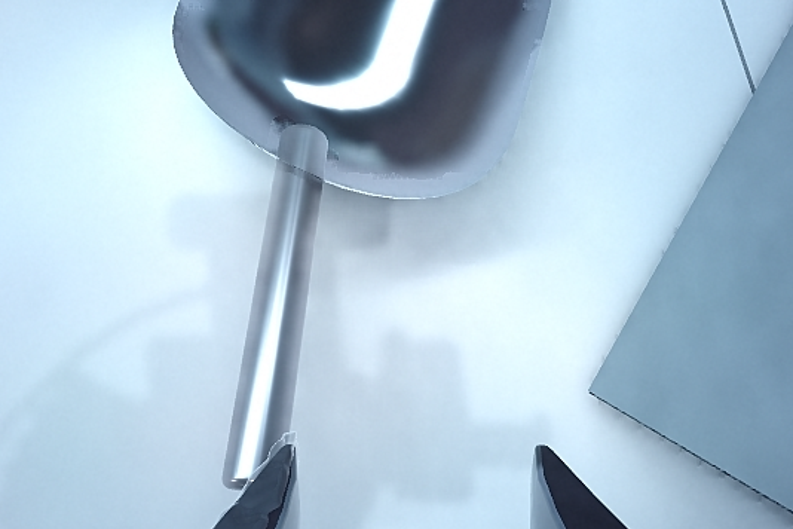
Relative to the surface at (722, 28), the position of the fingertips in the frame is lower.
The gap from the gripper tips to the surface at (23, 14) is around 27.8 centimeters.
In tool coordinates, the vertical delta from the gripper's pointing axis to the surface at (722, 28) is 5.2 centimeters up.
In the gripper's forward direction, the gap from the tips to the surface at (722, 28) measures 17.7 centimeters.
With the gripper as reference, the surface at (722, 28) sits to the right.
